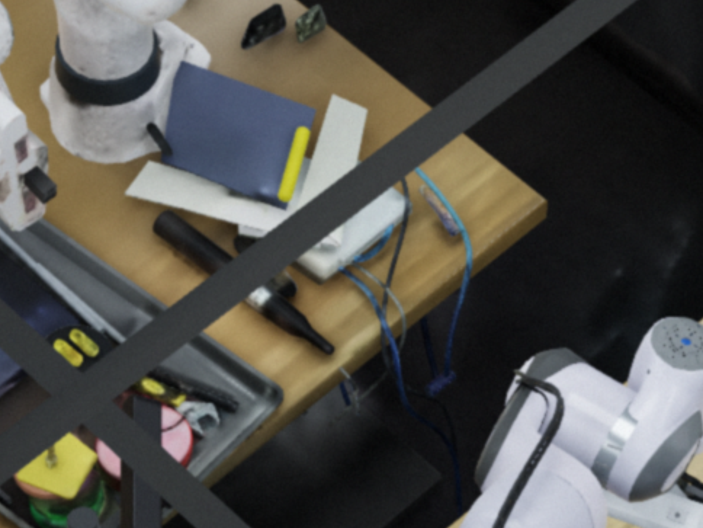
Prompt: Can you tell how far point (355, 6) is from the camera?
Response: 18.5 ft.

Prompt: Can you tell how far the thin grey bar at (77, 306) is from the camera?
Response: 14.8 ft.

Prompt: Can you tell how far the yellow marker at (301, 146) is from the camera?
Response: 15.0 ft.

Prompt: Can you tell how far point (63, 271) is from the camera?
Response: 14.9 ft.

